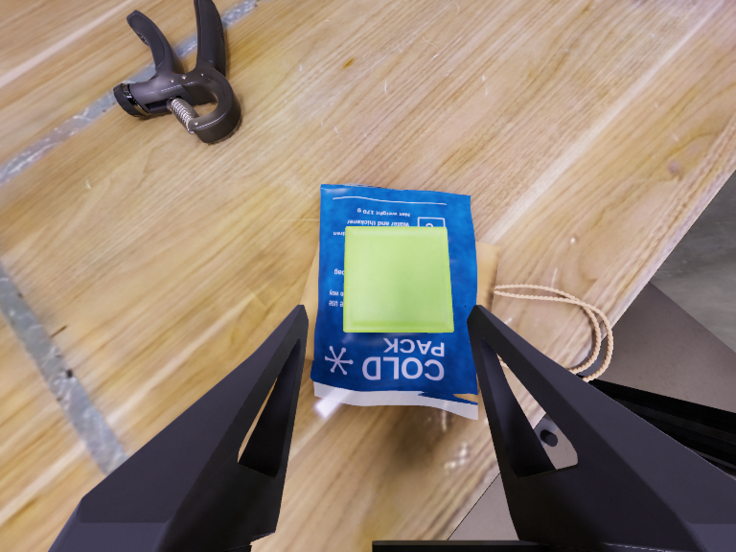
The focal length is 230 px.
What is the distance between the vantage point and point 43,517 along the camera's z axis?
0.15m

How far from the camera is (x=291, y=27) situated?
0.24 m

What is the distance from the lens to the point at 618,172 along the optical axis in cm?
20.5

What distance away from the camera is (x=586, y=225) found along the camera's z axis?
0.641 feet

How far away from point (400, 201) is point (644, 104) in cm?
26.3

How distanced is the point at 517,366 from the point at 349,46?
0.32 meters

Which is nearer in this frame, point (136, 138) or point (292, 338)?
point (292, 338)

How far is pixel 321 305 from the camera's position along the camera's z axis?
17.2cm

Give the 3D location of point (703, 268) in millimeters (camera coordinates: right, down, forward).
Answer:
(1282, -27, 877)

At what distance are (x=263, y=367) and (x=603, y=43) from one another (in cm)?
41.6

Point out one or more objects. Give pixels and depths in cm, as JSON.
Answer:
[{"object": "brown paper bag", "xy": [484, 249], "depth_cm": 18.3}, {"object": "green cube", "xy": [390, 270], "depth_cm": 11.6}, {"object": "black grip strengthener", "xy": [193, 85], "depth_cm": 20.4}]

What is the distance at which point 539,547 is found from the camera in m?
0.07

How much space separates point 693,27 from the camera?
0.24 m

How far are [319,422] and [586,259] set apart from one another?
9.75 inches

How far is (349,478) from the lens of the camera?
15.9 cm

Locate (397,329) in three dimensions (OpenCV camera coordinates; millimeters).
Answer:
(14, 25, 110)

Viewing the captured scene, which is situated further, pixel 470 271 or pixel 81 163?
pixel 81 163

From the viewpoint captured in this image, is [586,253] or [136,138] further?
[136,138]
